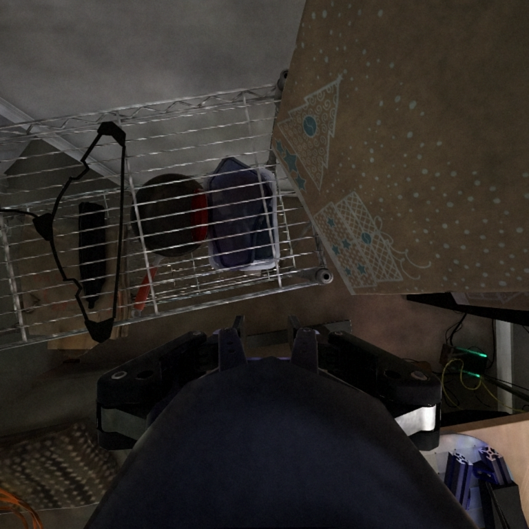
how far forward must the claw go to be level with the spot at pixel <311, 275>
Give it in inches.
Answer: Something like 9.3 in.
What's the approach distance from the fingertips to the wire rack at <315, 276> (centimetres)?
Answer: The wire rack at <315, 276>: 21.9 cm.
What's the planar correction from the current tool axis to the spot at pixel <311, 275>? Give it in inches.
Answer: You'd move 3.6 in right and 0.8 in up.
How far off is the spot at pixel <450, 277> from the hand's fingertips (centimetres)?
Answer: About 18.6 cm from the spot at pixel <450, 277>.
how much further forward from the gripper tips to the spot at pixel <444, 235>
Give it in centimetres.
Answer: Something like 1.8 cm.
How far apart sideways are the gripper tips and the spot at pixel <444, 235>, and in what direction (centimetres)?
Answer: About 16.6 cm right, I think.
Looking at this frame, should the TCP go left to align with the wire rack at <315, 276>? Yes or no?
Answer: No
